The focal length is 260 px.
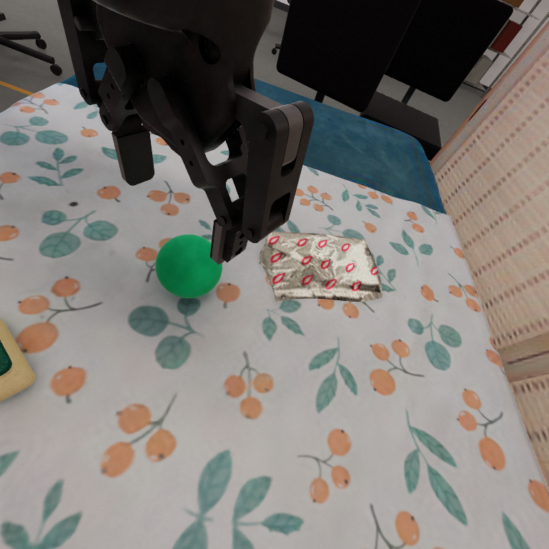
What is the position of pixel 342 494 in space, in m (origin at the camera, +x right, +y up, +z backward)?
(0.055, -0.178, -0.215)

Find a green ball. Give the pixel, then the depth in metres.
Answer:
[178,277], 0.232 metres

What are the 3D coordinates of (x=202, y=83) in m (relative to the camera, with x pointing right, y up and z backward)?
(-0.027, 0.072, -0.100)

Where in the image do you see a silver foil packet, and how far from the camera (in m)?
[347,261], 0.356 m

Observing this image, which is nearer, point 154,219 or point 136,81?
point 136,81

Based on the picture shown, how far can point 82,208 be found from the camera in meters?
0.30

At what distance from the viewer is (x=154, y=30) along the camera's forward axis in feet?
0.33

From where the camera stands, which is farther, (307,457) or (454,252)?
(454,252)

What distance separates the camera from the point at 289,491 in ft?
0.68

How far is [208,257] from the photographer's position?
0.24m

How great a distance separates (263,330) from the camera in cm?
27.6

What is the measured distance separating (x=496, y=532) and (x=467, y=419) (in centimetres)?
8.7

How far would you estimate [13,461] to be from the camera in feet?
0.58

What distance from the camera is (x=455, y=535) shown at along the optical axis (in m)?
0.22

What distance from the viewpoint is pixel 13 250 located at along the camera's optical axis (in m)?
0.26

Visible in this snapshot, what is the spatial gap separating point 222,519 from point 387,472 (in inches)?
5.60

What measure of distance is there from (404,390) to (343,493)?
0.12 meters

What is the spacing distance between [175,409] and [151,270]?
141 millimetres

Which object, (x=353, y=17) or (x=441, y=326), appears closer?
(x=441, y=326)
